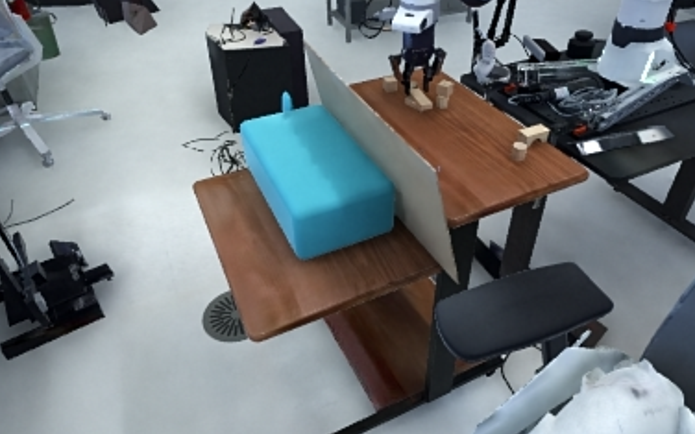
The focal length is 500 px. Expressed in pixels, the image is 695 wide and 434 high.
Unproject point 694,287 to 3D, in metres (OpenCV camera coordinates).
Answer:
(0.470, 0.094, 0.668)

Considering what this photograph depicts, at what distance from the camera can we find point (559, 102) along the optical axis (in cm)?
130.6

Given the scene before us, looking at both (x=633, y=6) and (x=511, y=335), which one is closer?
(x=511, y=335)

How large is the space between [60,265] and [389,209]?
1330mm

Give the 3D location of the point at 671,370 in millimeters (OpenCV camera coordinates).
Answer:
(480, 225, 733)

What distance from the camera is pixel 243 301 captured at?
96.3cm

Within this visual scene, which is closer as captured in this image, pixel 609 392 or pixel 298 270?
pixel 609 392

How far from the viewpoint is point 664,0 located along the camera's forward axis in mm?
1165

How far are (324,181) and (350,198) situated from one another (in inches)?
2.82

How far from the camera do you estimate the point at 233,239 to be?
109.9 centimetres

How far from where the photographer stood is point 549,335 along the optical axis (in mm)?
660

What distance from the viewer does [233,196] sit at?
1215 millimetres

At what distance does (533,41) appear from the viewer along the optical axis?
142.6 cm

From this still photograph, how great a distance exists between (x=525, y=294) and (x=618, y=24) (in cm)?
92.5

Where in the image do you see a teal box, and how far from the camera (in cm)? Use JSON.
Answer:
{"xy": [322, 157], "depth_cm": 108.7}

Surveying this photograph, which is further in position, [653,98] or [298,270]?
[653,98]

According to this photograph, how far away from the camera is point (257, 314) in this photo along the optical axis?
36.93 inches

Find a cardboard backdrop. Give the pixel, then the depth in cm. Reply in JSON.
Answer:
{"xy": [420, 196], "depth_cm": 89.9}

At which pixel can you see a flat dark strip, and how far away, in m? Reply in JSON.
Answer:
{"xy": [590, 146], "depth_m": 1.140}

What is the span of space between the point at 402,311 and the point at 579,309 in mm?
982
